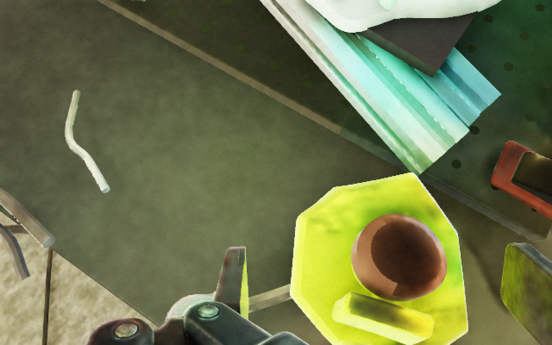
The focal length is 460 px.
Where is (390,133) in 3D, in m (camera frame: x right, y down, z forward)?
(0.068, -0.023, 0.272)

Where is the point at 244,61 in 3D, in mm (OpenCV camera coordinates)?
(-20, -70, 293)

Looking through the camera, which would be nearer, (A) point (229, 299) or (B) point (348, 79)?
(A) point (229, 299)

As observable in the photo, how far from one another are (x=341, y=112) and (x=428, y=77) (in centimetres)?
5.4

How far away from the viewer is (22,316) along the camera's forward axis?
0.957 metres

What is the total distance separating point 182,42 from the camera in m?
0.300

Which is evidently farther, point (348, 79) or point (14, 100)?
point (14, 100)

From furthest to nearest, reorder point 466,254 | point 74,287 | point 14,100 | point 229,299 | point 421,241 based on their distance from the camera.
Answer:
point 74,287
point 14,100
point 466,254
point 421,241
point 229,299

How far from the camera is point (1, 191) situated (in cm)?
24.1

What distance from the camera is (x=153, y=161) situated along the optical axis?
0.288 meters

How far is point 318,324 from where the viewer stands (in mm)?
209

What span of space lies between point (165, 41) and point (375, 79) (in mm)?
145

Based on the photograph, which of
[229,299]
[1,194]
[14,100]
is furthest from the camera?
[14,100]

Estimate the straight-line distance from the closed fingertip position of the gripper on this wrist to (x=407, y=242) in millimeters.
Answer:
24

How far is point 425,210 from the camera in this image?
0.204m

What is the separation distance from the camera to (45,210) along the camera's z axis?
0.279 metres

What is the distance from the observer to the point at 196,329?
4.09 inches

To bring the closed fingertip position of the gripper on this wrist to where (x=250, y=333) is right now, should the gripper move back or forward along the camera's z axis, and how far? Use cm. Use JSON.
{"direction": "back", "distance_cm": 6.8}

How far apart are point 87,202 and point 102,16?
13.0cm

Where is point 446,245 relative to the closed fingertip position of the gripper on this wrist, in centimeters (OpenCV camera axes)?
(4.1, 0.2, 3.3)

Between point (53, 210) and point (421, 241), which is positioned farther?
point (53, 210)

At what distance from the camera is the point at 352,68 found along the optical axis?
10.24 inches

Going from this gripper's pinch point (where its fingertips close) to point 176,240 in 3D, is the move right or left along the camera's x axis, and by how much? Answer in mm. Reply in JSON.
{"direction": "left", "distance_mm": 93}

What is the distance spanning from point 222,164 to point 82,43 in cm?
12.8

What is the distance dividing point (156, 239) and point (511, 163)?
0.215 m

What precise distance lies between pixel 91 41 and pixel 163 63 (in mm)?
52

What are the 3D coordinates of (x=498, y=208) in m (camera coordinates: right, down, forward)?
(0.130, 0.021, 0.268)
